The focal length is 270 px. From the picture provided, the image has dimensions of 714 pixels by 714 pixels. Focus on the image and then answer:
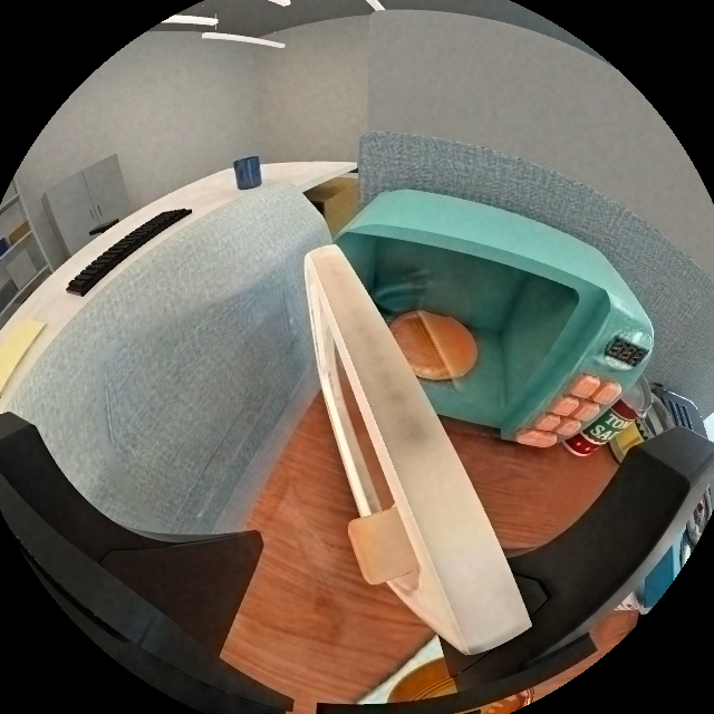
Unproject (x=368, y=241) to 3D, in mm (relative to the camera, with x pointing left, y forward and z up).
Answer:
(-9, 191, 88)

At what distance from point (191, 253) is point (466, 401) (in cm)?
28.8

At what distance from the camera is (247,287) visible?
0.248 m

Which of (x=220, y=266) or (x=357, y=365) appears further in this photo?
(x=220, y=266)

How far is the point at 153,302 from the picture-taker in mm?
183

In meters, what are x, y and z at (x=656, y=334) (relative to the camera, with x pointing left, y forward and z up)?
(-0.336, 0.162, 0.026)

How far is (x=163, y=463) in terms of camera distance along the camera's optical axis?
17.4cm

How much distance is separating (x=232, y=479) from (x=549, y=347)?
0.334m

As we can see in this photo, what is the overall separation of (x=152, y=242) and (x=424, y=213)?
0.602m

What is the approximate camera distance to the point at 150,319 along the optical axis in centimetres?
17.7

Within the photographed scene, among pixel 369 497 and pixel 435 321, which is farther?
pixel 435 321

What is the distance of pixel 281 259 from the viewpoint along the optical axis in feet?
0.949

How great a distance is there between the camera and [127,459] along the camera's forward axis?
14.0cm

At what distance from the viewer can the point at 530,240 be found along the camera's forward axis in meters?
0.115

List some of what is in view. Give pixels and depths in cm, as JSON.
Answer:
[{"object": "teal toy microwave", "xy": [571, 356], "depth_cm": 12.0}, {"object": "light blue towel", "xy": [428, 648], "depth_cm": 9.3}, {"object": "blue mug", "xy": [249, 179], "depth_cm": 61.4}, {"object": "black keyboard", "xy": [169, 220], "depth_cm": 48.1}]

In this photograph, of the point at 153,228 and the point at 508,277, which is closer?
the point at 508,277

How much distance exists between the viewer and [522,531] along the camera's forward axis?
15.0 centimetres

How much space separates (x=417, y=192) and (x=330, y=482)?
21.9cm
